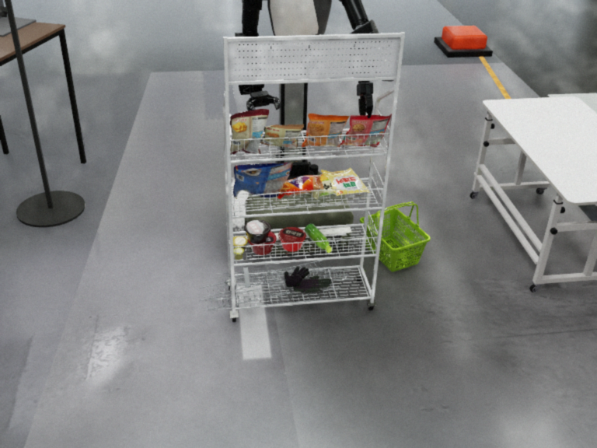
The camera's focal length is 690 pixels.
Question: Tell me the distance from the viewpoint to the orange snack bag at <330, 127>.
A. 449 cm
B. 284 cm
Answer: B. 284 cm

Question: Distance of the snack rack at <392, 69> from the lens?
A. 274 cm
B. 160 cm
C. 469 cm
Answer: A. 274 cm

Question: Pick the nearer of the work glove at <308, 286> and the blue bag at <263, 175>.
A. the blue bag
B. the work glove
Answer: A. the blue bag

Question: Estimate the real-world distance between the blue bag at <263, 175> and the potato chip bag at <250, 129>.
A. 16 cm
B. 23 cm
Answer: B. 23 cm

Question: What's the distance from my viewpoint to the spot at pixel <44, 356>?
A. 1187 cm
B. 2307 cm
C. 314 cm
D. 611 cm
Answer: C. 314 cm

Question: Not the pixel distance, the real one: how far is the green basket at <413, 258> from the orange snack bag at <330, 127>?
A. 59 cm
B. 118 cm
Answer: B. 118 cm

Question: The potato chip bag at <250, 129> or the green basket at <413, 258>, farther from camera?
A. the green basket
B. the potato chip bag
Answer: A. the green basket

